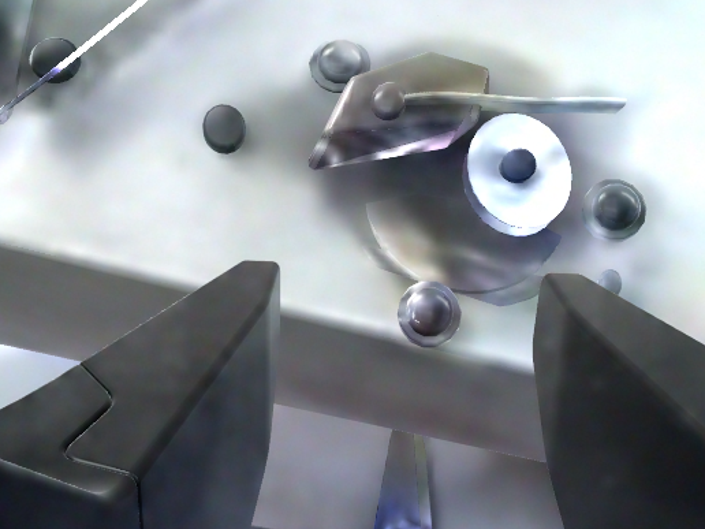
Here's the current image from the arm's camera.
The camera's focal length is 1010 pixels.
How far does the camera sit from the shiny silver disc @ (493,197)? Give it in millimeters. Approximately 175 millimeters.
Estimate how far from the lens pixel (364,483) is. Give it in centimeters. Roughly 39.7 centimeters.
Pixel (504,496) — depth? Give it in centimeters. I'd estimate 39.6 centimeters.
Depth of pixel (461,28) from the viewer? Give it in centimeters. Depth: 19.5 centimeters.
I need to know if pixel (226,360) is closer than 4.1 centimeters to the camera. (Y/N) N
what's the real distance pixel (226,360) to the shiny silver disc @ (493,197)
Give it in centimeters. Straight line: 10.2 centimeters.
